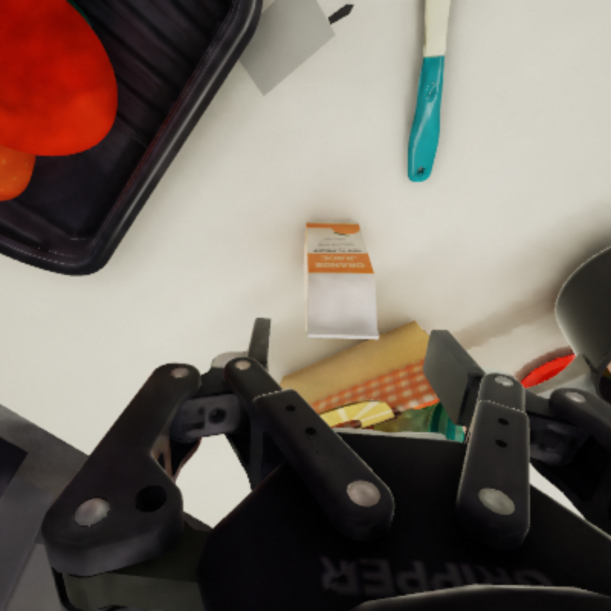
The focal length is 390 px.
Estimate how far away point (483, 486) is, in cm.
7.5
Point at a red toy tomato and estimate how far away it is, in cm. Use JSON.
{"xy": [48, 64], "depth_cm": 17.2}
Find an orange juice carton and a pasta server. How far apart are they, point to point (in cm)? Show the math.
Orange juice carton: at (335, 245), depth: about 24.9 cm
Pasta server: at (420, 135), depth: about 23.5 cm
Gap across the image: about 8.2 cm
Depth gap = 24.9 - 23.5 = 1.4 cm
Total distance = sqrt(gap across the image^2 + depth gap^2) = sqrt(8.2^2 + 1.4^2) = 8.3 cm
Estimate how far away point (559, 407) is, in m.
0.113
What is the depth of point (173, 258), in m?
0.302
